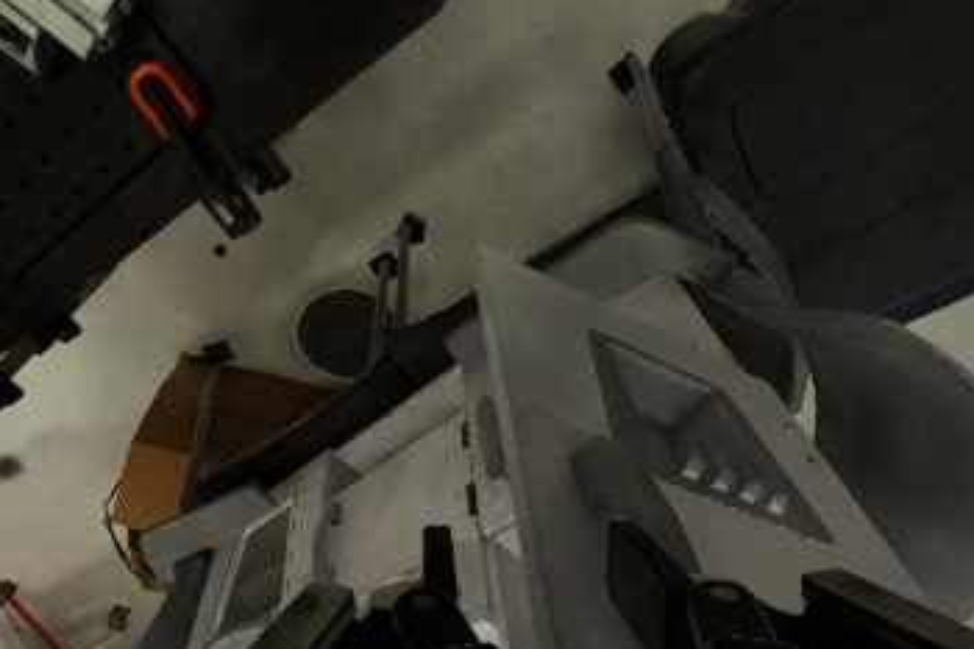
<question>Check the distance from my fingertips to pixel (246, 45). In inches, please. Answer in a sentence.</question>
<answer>The distance separating pixel (246, 45) from the fingertips is 14 in.</answer>
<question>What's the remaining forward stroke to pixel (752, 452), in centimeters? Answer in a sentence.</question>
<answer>Ignoring sideways offset, pixel (752, 452) is ahead of the fingertips along the gripper's axis by 18 cm.</answer>
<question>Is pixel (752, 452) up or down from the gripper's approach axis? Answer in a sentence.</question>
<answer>In the gripper's frame, the vertical direction toward pixel (752, 452) is down.</answer>
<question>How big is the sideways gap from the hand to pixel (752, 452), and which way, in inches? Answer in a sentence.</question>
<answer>In the left-right direction, pixel (752, 452) is displaced from the claw by 6 in right.</answer>
